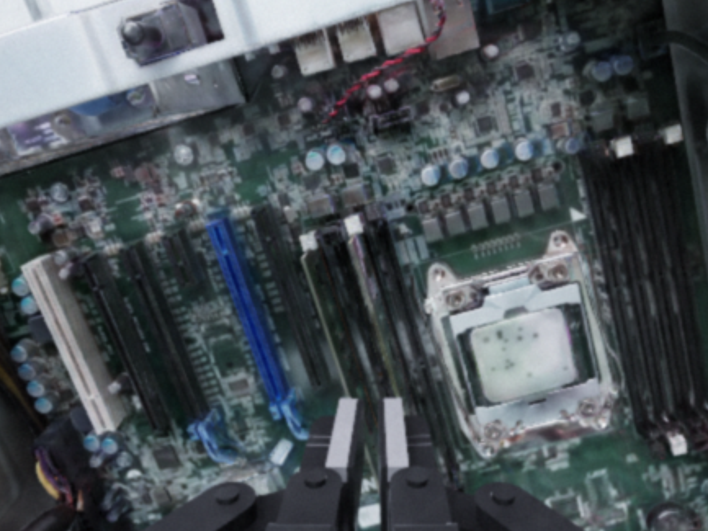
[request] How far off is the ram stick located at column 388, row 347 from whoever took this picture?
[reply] 282 millimetres
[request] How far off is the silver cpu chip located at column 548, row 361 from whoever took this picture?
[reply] 297 millimetres
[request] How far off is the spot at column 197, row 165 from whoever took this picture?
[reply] 289 millimetres
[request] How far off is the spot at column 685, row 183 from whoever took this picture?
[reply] 280 millimetres
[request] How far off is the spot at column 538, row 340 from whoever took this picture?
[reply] 294 millimetres
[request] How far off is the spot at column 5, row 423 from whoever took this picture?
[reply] 311 millimetres
